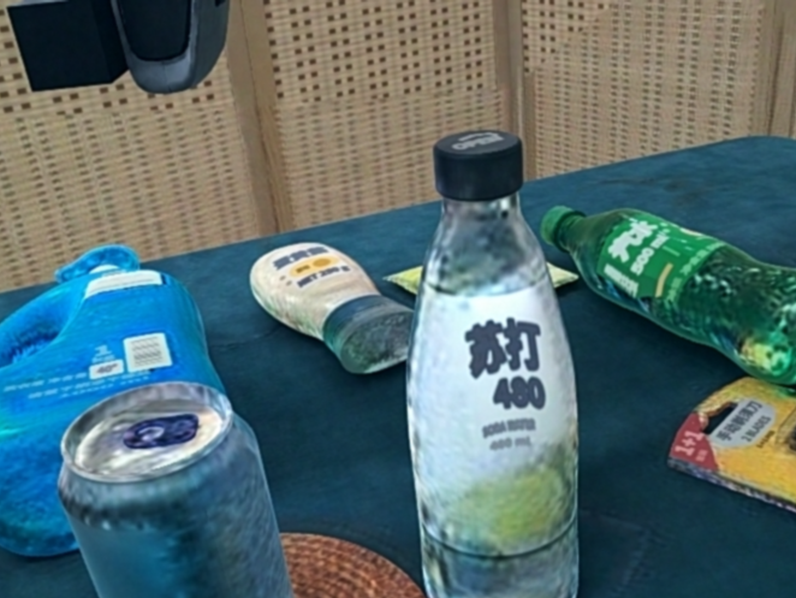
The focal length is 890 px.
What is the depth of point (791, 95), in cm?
117.1
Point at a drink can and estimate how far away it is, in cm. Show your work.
Pixel: (164, 514)
Edge pixels: (87, 569), (276, 523)
Apparent size = sqrt((276 - 87)^2 + (569 - 523)^2) = 195 px
Real size: about 6.3 cm
Distance from the camera = focal length * real size / apparent size = 890 * 6.3 / 195 = 28.8 cm
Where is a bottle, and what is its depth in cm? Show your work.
Pixel: (477, 563)
Edge pixels: (408, 424), (576, 413)
Apparent size = sqrt((576 - 408)^2 + (424 - 413)^2) = 168 px
Real size: about 6.3 cm
Distance from the camera = focal length * real size / apparent size = 890 * 6.3 / 168 = 33.4 cm
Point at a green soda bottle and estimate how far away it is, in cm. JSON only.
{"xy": [758, 335], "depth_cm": 48.4}
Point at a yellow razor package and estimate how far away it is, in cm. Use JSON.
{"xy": [774, 437], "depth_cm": 46.4}
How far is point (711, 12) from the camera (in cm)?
121.7
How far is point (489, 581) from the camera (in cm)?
34.5
